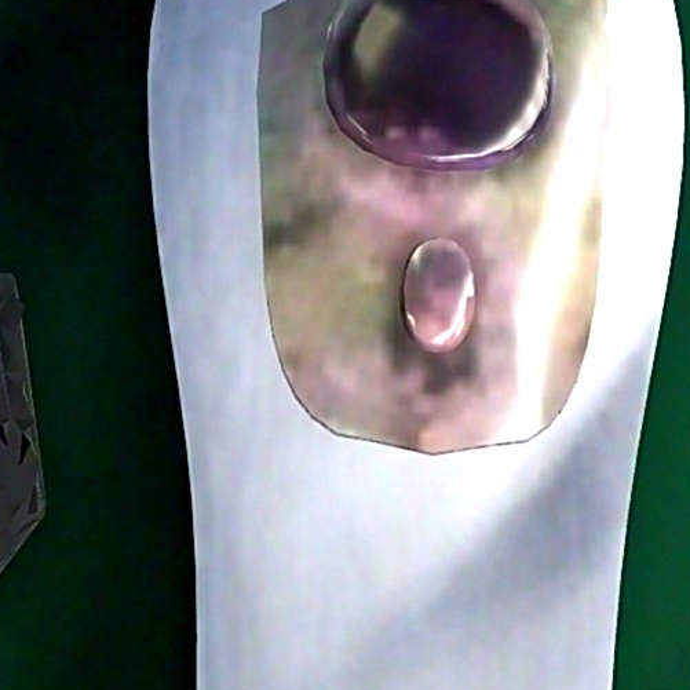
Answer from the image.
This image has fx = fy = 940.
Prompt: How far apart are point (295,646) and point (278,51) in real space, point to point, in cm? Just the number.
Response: 6.2

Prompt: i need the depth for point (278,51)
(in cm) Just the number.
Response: 10.2

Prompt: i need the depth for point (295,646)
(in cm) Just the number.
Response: 9.3

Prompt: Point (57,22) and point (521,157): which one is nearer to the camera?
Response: point (521,157)

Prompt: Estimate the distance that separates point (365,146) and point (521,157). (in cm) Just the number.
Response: 1.7

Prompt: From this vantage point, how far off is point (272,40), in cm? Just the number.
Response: 10.2

